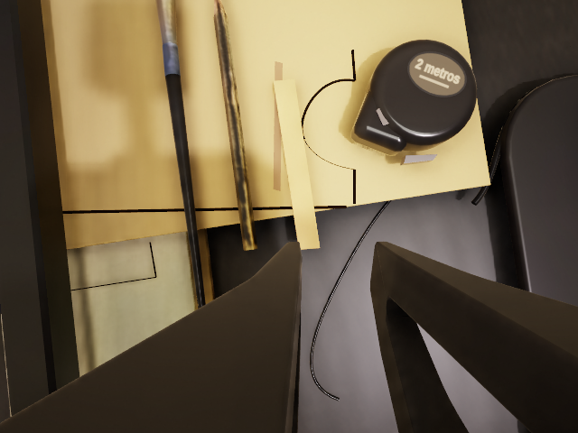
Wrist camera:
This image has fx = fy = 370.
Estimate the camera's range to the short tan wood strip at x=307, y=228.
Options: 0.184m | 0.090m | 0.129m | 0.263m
0.184m
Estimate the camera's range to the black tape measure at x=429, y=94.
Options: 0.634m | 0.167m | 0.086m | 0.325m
0.167m
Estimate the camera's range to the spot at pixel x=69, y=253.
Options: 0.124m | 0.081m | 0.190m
0.190m
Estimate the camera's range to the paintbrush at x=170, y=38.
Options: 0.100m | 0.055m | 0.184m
0.184m
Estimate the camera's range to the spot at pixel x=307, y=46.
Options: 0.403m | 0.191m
0.191m
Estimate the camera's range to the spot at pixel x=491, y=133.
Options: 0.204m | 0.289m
0.204m
